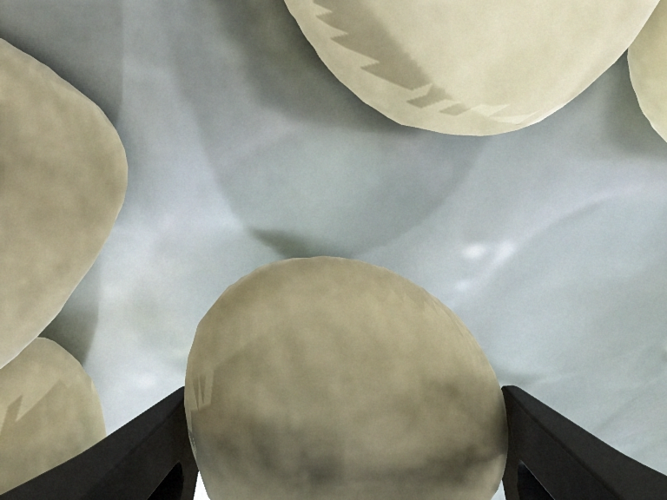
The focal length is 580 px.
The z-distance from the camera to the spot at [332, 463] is 81 mm.
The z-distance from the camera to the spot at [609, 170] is 138 mm.
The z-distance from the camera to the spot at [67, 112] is 87 mm.
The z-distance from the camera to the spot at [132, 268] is 130 mm.
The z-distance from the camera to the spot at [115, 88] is 103 mm.
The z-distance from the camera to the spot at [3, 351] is 88 mm.
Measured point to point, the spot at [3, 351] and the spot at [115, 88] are 48 mm apart.
